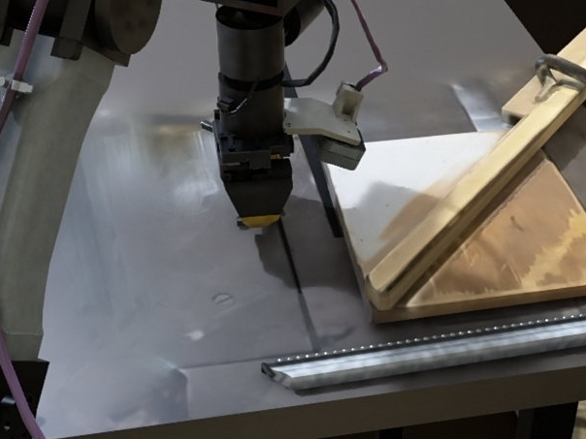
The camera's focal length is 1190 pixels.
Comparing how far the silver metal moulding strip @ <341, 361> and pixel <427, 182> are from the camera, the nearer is the silver metal moulding strip @ <341, 361>.
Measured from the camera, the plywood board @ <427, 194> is 112.2 centimetres away.
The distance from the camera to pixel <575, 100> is 123.8 centimetres.
